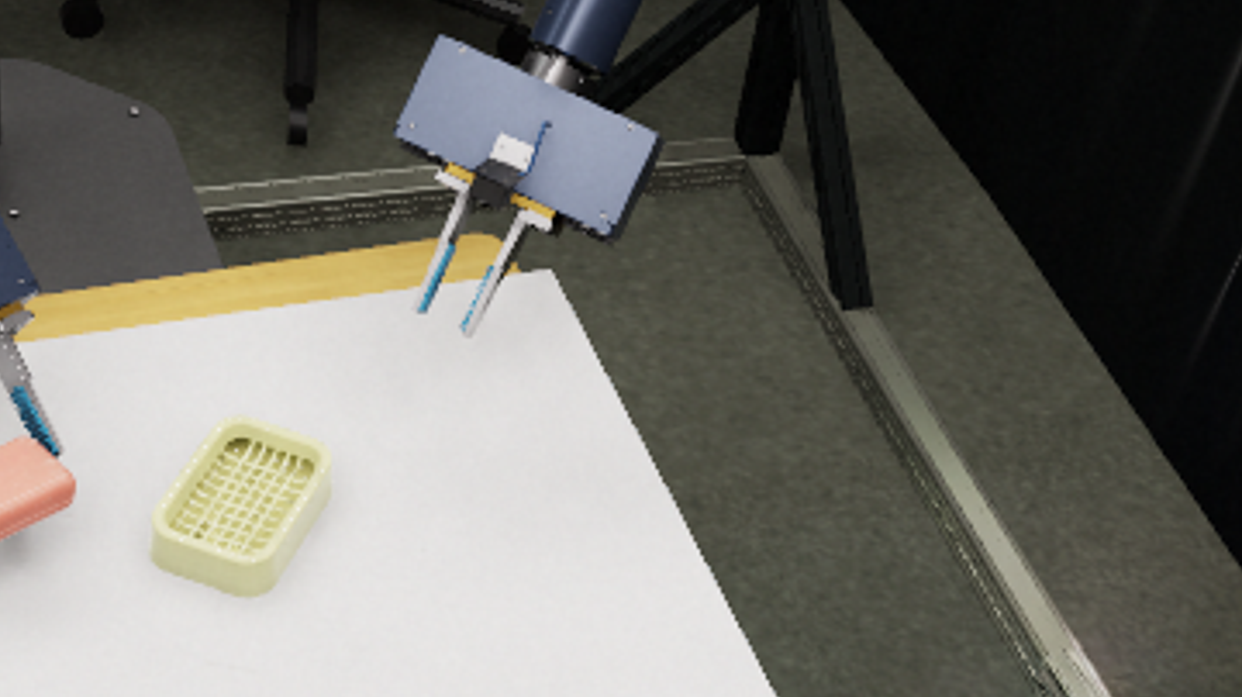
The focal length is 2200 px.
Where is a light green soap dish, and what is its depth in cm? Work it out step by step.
Pixel: (246, 574)
Endpoints: (183, 469), (302, 544)
Span in pixels = √((302 - 183)² + (544 - 469)²) = 141 px
True span ≈ 9.3 cm
Depth = focal length · true span / span in pixels = 2200 · 9.3 / 141 = 145.1 cm
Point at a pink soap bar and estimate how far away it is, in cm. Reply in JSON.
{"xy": [1, 474], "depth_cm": 135.0}
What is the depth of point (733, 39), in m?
3.166
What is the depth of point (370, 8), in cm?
311.0
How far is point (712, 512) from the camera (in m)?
2.433
